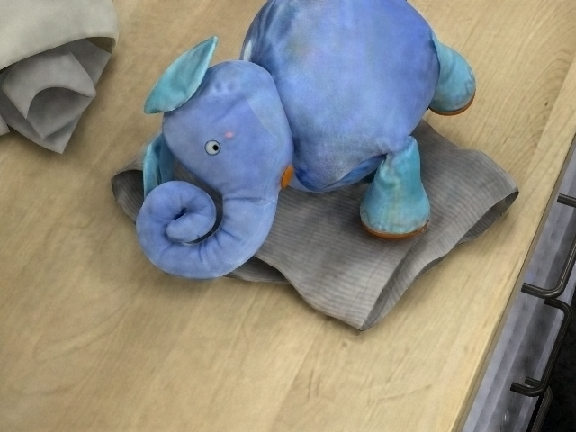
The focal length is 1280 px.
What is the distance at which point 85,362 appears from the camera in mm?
846

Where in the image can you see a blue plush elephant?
(254, 122)

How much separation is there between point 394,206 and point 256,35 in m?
0.151

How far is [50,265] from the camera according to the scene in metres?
0.897

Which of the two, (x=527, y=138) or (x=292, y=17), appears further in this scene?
(x=527, y=138)

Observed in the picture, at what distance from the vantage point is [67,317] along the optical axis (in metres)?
0.869

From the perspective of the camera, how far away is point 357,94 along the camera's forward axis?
82.9 centimetres

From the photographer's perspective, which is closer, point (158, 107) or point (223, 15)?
point (158, 107)

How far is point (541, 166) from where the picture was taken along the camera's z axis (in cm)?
94.7

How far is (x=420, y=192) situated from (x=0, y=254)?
0.982 ft

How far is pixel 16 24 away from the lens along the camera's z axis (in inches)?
37.90

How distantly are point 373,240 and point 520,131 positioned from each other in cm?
17.1

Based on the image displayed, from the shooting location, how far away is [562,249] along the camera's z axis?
1.191m

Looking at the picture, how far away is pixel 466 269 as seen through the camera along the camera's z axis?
0.889 metres

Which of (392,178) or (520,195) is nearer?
(392,178)

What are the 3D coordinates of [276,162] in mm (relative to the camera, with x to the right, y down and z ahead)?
(-7, -35, 824)

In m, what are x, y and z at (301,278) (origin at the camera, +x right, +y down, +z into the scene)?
(0.009, 0.043, 0.869)

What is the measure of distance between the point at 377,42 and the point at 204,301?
0.210 metres
